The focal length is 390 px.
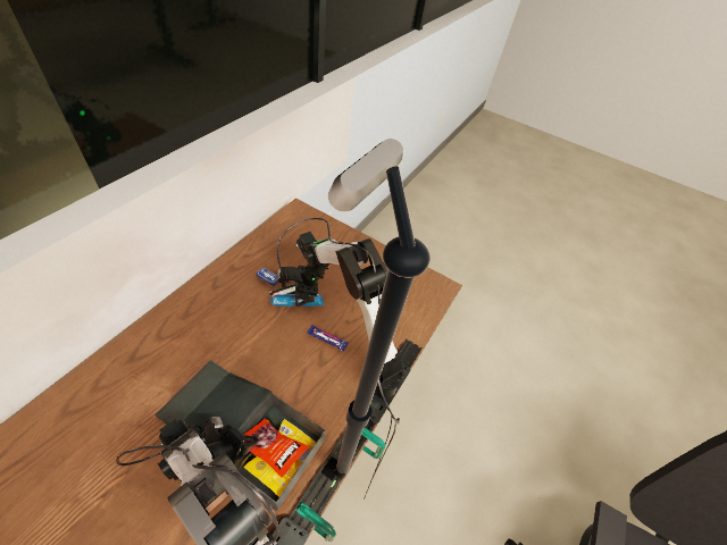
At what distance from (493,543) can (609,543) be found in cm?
69.9

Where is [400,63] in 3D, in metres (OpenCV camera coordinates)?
(0.190, -1.078, 2.003)

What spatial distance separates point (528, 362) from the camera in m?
2.157

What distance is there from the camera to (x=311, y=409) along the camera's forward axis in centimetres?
110.7

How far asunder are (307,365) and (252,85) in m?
0.966

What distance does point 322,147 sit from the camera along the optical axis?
173.8 centimetres

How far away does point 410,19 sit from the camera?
6.851ft

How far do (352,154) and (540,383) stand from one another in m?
1.569

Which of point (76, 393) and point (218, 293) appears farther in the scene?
point (218, 293)

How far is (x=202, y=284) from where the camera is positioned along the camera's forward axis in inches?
52.93

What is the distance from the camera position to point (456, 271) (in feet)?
8.343

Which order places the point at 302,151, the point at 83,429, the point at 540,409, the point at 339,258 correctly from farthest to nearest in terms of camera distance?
1. the point at 540,409
2. the point at 302,151
3. the point at 83,429
4. the point at 339,258

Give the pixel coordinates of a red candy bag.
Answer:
[287,449]

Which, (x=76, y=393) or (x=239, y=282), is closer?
(x=76, y=393)

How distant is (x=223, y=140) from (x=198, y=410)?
2.735 ft

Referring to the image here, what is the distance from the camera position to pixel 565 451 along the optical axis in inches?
73.19

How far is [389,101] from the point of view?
82.93 inches

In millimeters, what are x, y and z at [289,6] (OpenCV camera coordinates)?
(-252, -901, 1317)
